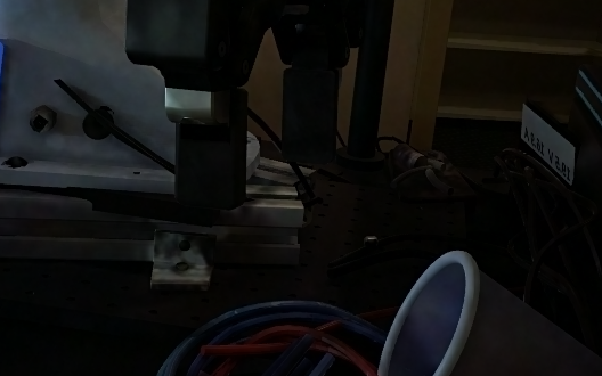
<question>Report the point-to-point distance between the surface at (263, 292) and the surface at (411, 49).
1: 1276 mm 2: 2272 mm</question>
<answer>1</answer>
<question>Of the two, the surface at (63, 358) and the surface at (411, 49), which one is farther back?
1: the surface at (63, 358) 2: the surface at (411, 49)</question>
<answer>2</answer>
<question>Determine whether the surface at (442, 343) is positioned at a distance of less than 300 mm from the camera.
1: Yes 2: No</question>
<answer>2</answer>
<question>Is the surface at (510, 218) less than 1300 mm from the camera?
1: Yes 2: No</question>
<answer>1</answer>
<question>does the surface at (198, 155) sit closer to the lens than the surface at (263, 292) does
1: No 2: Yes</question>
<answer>2</answer>
